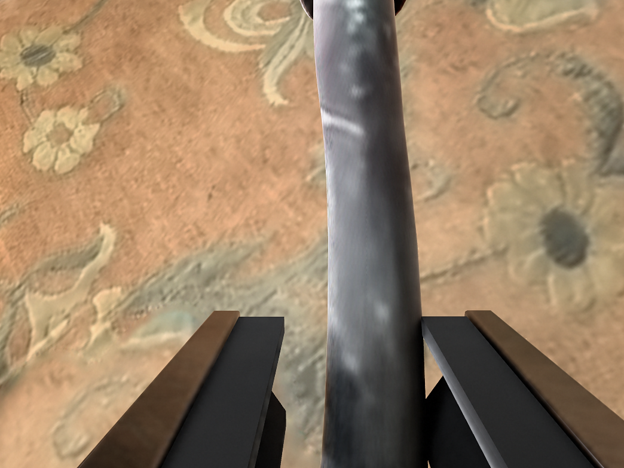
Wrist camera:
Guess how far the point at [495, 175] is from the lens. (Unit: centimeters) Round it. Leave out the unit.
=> 15
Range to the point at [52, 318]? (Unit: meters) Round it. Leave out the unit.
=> 0.17
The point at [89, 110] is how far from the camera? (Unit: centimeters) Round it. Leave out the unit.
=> 21
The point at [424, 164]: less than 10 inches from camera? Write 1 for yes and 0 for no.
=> 1
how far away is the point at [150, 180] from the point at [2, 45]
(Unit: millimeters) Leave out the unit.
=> 130
